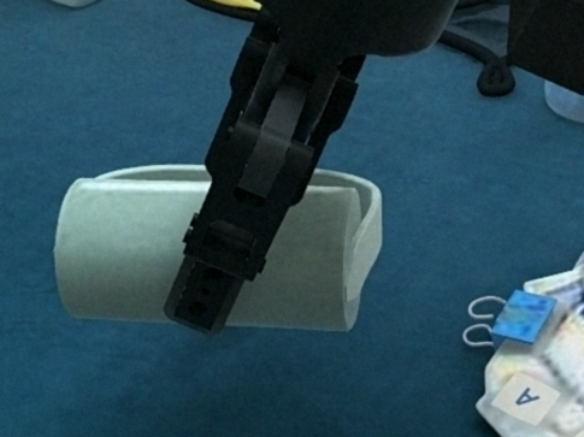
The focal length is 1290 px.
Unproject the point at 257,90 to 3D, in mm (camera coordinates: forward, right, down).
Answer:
(396, -11, -39)

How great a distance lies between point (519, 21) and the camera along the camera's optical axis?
0.376 meters

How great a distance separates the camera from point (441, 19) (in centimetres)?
39.8

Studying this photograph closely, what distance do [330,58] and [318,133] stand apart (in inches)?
1.43

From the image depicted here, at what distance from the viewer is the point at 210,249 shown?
40.9cm

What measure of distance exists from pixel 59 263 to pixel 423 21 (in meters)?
0.162

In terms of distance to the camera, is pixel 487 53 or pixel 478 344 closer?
pixel 478 344

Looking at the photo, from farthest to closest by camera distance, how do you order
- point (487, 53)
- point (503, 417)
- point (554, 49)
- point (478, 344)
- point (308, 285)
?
point (487, 53) → point (478, 344) → point (503, 417) → point (308, 285) → point (554, 49)

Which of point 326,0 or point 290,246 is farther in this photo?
point 290,246

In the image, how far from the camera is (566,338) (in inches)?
21.37

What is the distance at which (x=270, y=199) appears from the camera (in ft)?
1.265

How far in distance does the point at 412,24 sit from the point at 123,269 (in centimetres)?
14.2

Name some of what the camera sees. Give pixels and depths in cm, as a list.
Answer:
- blue binder clip (513, 316): 55.1 cm

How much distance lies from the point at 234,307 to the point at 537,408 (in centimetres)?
13.9

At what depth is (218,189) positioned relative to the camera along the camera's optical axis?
388mm

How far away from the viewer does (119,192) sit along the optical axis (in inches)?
18.57

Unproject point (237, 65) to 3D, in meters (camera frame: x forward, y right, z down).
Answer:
(0.415, -0.017, -0.049)

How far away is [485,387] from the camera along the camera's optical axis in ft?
1.749
